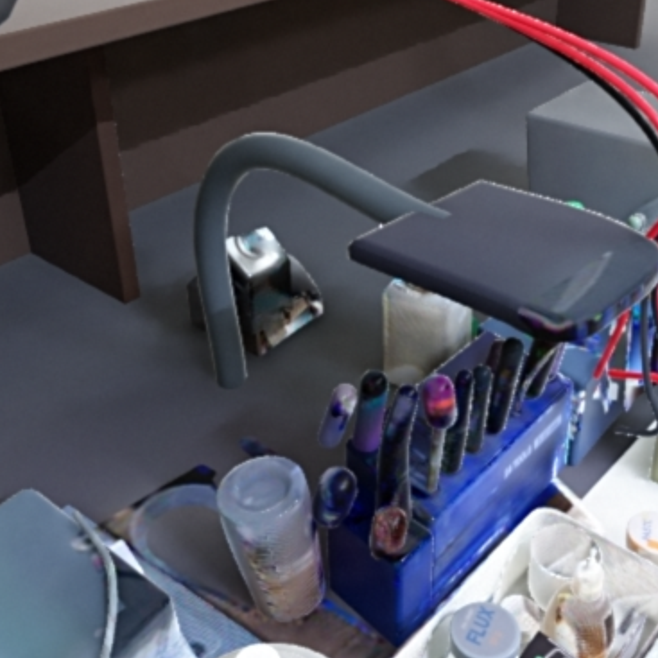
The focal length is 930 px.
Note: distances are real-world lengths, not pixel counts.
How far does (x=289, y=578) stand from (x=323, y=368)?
0.821ft

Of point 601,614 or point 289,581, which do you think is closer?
point 601,614

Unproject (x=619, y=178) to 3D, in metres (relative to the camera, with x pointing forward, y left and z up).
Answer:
(0.760, -0.244, 0.126)

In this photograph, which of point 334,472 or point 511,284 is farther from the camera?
point 334,472

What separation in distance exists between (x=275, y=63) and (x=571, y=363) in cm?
60.8

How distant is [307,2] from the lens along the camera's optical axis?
1.073 metres

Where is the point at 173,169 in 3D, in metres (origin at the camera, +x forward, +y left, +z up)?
(1.018, 0.170, 0.175)

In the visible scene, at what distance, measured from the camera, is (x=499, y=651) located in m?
0.466

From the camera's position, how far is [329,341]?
78.1 cm

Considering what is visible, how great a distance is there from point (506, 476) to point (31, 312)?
467 mm

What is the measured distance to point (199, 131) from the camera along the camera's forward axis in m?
1.026

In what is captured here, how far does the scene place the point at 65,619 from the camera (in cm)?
49.7

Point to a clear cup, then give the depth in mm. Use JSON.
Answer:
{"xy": [251, 526], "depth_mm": 496}

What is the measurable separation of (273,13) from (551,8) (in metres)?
0.649

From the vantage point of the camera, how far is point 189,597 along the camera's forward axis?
0.561 metres

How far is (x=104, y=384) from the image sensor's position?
743 mm

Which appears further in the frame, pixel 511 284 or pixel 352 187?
pixel 352 187

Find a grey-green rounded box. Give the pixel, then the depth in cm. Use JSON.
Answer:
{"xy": [11, 572], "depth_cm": 52.6}

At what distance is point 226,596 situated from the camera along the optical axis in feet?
1.857
